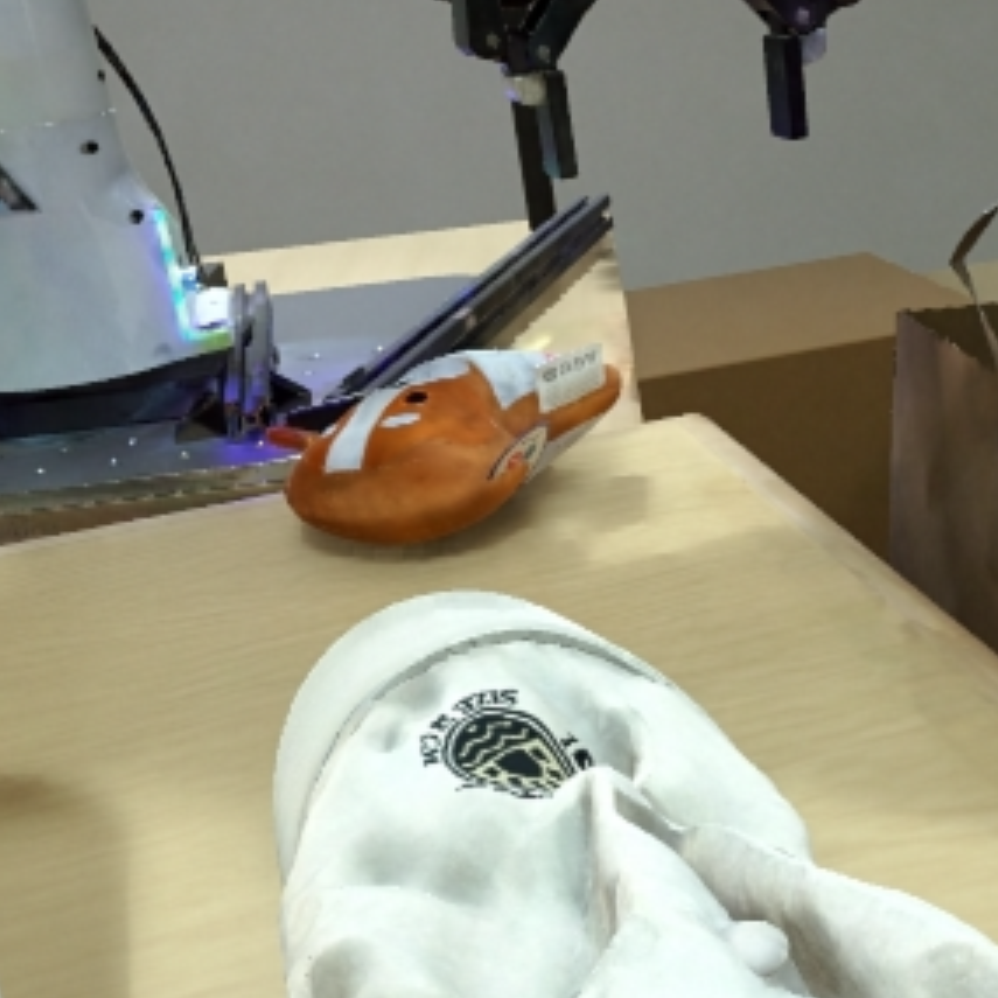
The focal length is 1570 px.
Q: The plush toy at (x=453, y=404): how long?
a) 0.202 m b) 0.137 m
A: b) 0.137 m
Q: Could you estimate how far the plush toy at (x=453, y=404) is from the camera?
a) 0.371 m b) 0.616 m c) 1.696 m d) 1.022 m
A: b) 0.616 m
